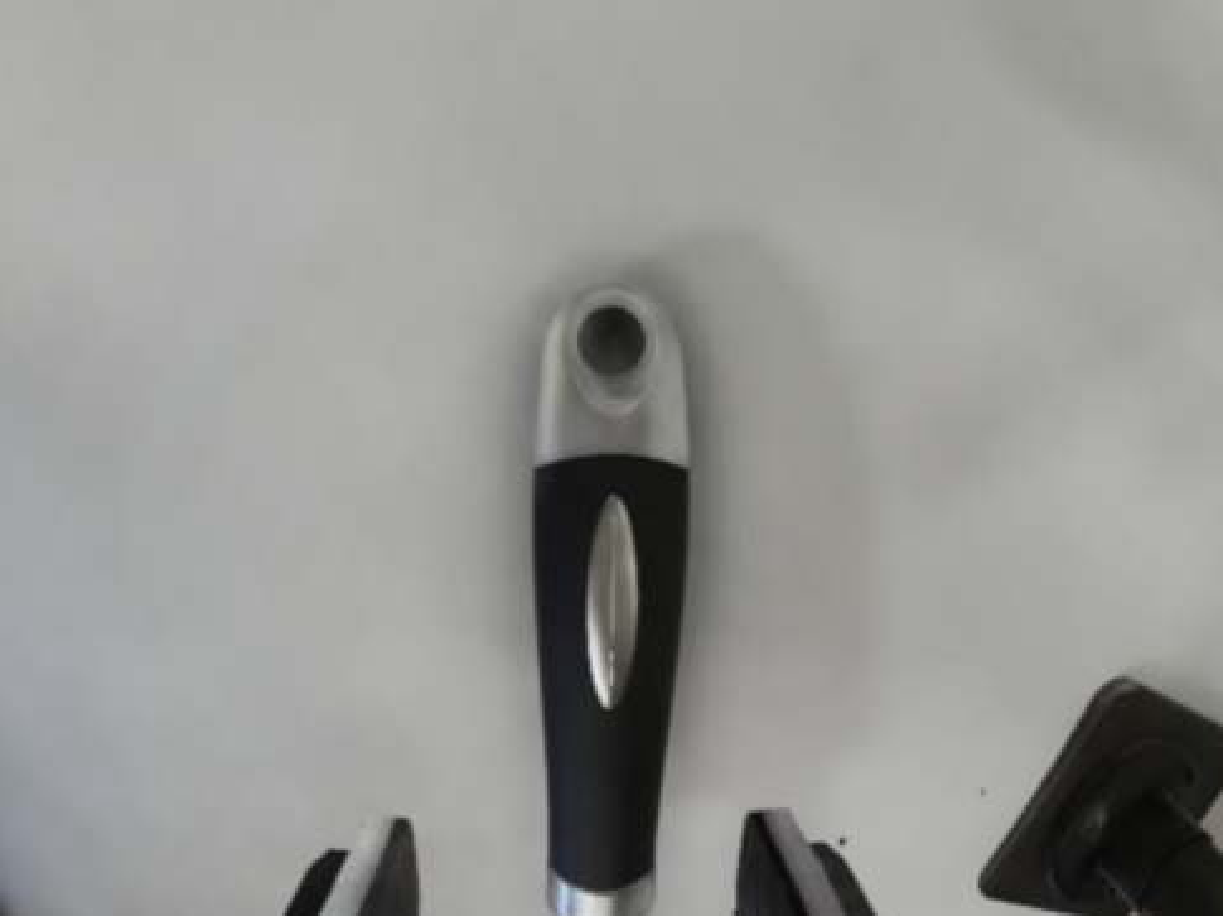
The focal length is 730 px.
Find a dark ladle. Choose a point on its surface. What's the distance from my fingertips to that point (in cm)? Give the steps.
Where the fingertips would meet: pixel (577, 847), depth ≈ 11.2 cm
Dark ladle: pixel (621, 490), depth ≈ 12.6 cm
Ahead = object depth − fingertip depth = 12.6 − 11.2 = 1.4 cm
Right of the fingertips ≈ 0.8 cm
Down from the fingertips ≈ -5.9 cm
Straight-line distance = √(ahead² + right² + down²) = √(1.4² + 0.8² + (-5.9)²) = 6.1 cm
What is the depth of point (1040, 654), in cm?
15.6
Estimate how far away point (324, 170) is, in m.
0.135
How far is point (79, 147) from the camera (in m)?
0.133
